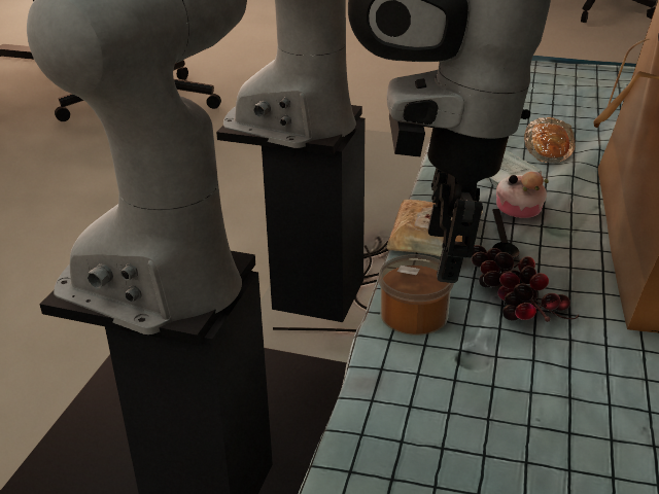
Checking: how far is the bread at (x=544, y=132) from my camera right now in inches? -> 49.8
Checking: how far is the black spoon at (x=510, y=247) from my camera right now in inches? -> 41.9
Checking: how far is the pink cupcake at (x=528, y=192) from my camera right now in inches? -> 43.9
